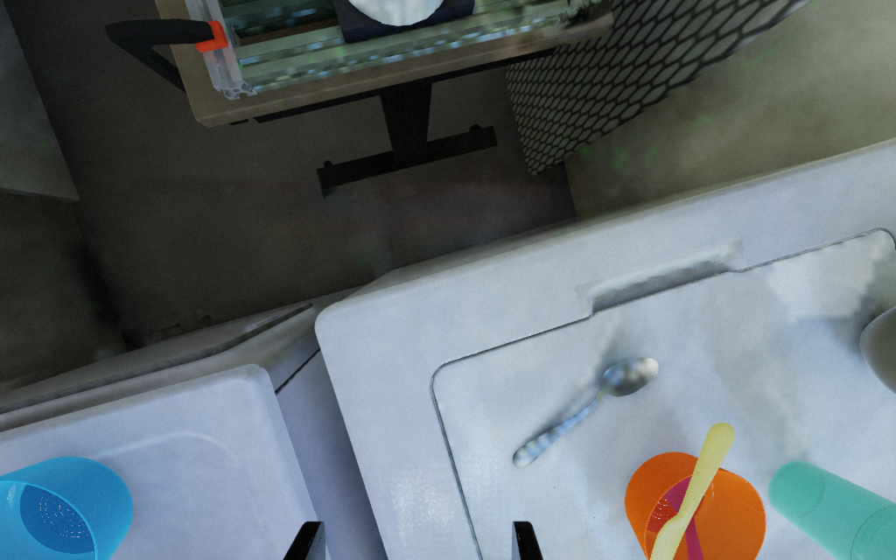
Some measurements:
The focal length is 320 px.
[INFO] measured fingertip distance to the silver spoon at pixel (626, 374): 26.6 cm
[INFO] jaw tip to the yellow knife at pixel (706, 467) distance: 28.5 cm
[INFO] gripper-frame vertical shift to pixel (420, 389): 1.9 cm down
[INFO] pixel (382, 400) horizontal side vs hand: left
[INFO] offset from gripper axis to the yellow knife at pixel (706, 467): 23.4 cm to the right; 7.4 cm down
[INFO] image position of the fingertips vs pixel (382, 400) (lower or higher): lower
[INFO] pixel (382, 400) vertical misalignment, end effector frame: 2.8 cm down
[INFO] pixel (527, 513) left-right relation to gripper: right
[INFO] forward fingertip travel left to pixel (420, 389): 17.6 cm
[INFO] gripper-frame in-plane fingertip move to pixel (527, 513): 9.2 cm to the right; 15.2 cm down
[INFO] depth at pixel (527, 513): 32.6 cm
